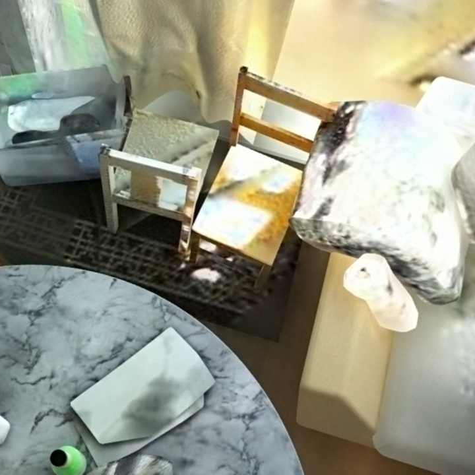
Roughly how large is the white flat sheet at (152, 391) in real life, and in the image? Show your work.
Actual size ~ 25.6 cm
Endpoints: (85, 443), (199, 356)
Size in the image = sqrt((199 - 85)**2 + (443 - 356)**2) = 143 px
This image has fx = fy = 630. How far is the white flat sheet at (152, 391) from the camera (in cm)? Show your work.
Depth = focal length * actual size / size in the image = 630 * 25.6 / 143 = 112.8 cm
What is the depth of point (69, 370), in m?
1.17
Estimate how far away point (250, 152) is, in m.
1.90
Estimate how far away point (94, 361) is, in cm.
118.1
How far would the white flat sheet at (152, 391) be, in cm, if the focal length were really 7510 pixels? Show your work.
Depth = focal length * actual size / size in the image = 7510 * 25.6 / 143 = 1344.4 cm
